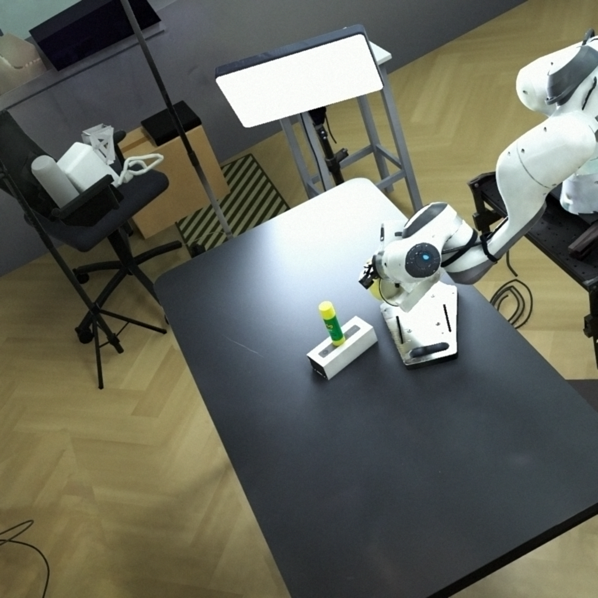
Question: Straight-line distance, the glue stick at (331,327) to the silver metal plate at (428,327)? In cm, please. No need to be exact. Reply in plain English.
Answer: From the glue stick at (331,327) to the silver metal plate at (428,327) it is 22 centimeters.

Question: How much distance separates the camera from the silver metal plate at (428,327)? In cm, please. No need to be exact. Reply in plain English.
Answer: The distance between the camera and the silver metal plate at (428,327) comes out to 207 centimeters.

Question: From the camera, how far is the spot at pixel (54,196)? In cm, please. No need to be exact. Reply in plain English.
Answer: Measured from the camera, the spot at pixel (54,196) is 333 centimeters away.

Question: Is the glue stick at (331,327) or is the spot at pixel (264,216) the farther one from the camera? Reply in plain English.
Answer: Between the spot at pixel (264,216) and the glue stick at (331,327), the one that lies farther from the camera is the spot at pixel (264,216).

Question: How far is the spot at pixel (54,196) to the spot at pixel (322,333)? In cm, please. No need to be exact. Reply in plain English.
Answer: Going straight from the spot at pixel (54,196) to the spot at pixel (322,333) covers 155 centimeters.

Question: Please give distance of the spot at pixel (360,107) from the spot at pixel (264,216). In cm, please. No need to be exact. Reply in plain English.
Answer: A straight line from the spot at pixel (360,107) to the spot at pixel (264,216) would be 69 centimeters long.

